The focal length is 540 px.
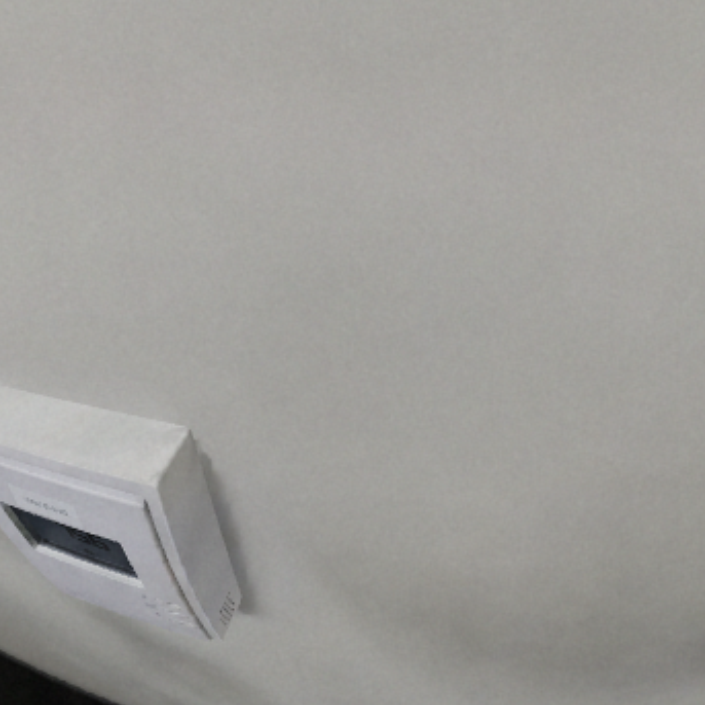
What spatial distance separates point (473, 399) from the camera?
4.24 inches

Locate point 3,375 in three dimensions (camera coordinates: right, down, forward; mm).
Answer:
(-104, 5, 139)

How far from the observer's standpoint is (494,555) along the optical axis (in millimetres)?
147

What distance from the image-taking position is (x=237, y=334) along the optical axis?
0.358 feet

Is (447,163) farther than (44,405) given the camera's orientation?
No

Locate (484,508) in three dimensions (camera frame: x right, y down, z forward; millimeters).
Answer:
(34, 39, 132)

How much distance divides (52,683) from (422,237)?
136.2 cm

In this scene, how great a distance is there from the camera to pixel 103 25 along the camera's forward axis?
0.07 m

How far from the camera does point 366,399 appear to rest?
0.11 metres

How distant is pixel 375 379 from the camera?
0.360 ft

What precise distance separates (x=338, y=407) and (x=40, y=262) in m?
0.07

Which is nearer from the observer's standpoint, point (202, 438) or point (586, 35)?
point (586, 35)

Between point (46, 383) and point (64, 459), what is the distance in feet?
0.08

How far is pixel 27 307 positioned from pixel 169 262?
48 mm

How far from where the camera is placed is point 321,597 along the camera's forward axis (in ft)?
0.63

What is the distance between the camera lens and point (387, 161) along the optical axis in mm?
79

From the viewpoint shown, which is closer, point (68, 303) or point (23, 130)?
point (23, 130)

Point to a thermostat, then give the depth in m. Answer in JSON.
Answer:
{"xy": [95, 514], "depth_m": 0.133}
